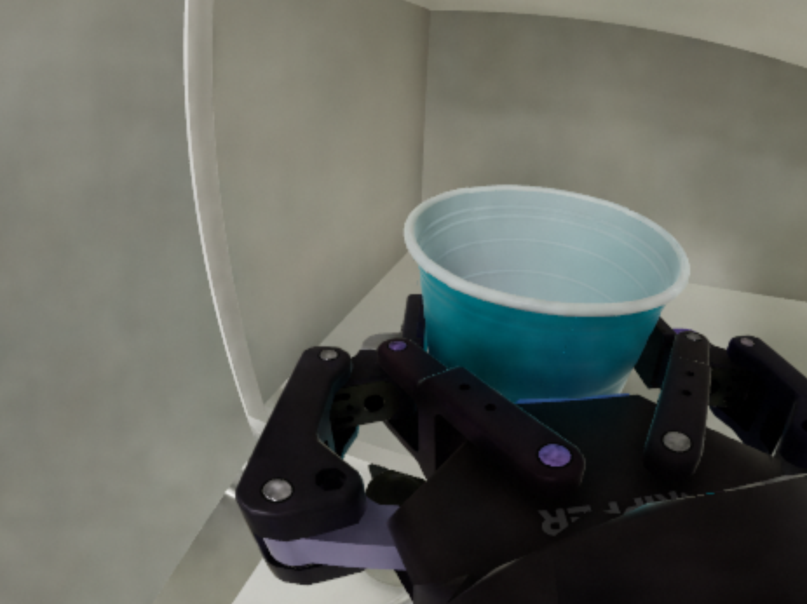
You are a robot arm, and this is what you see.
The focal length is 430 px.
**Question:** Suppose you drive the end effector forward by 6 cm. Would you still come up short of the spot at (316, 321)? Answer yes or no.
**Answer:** Yes

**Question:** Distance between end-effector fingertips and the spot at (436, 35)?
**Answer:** My estimate: 352 mm.

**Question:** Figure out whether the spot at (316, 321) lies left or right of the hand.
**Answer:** Hmm, left.

